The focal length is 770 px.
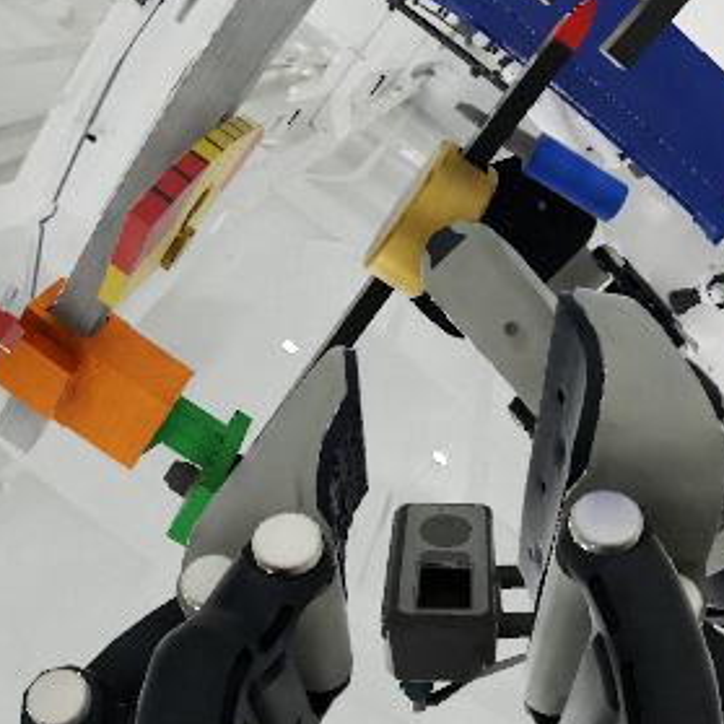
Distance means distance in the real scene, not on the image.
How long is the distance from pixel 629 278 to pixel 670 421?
0.149 metres

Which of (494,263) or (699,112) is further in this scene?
(699,112)

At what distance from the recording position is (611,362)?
87mm

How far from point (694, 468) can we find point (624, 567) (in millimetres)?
17

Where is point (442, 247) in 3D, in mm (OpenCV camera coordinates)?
(18, -26, 174)

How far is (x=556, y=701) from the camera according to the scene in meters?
0.099

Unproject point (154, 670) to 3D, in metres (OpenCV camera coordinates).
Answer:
(-0.020, 0.029, 0.068)

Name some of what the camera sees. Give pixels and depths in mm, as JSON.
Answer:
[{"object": "scale", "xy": [144, 240], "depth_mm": 157}, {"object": "rod", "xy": [509, 102], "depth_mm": 173}, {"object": "pendulum bob", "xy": [406, 232], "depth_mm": 176}, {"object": "column", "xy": [271, 19], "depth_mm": 170}, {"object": "orange block", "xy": [76, 390], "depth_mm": 218}]

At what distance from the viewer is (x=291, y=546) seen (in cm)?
8.5

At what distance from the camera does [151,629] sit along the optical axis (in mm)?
91

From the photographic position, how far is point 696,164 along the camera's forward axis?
1144 millimetres

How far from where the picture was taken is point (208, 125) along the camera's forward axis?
0.603ft

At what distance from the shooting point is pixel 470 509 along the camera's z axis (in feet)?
0.928

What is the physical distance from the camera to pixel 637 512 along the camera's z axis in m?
0.078

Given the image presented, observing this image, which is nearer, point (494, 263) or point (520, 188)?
point (494, 263)

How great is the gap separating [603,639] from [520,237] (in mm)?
158

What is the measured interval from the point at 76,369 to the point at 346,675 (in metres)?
0.139
